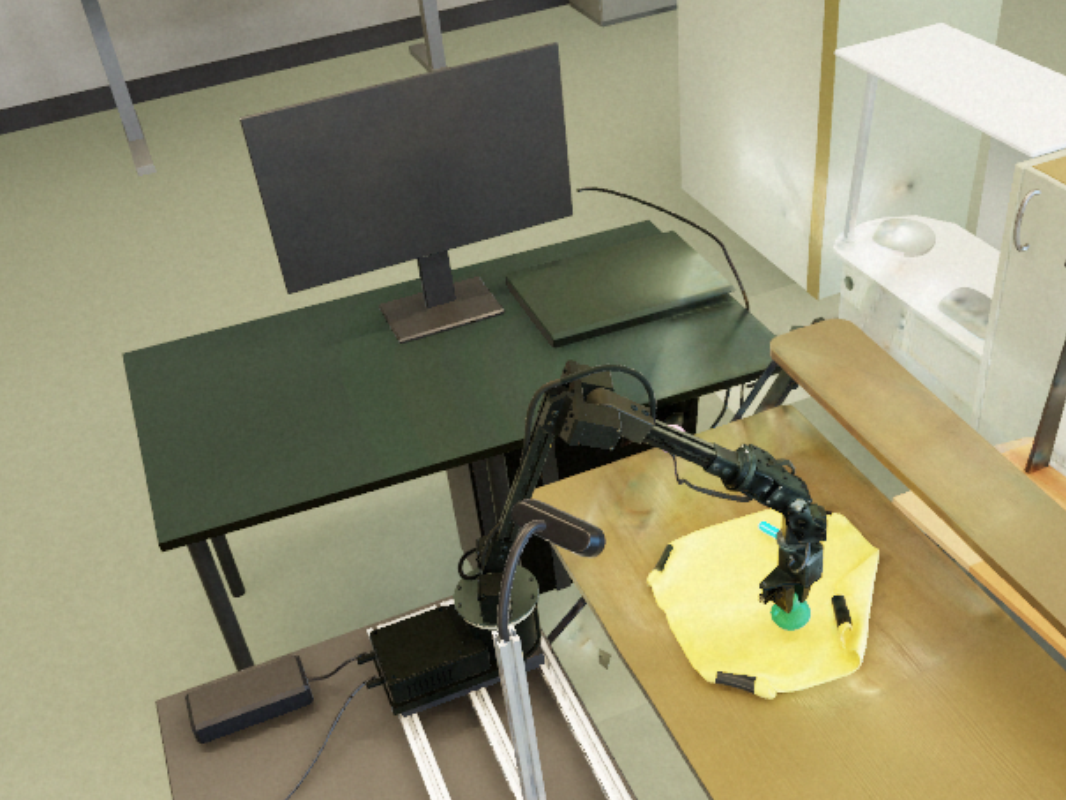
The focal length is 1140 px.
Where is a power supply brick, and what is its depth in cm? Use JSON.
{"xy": [258, 686], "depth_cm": 135.5}
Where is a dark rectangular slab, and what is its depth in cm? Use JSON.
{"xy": [649, 288], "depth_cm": 214.7}
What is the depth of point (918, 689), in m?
1.305
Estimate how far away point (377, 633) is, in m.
1.335
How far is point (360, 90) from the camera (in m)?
1.894
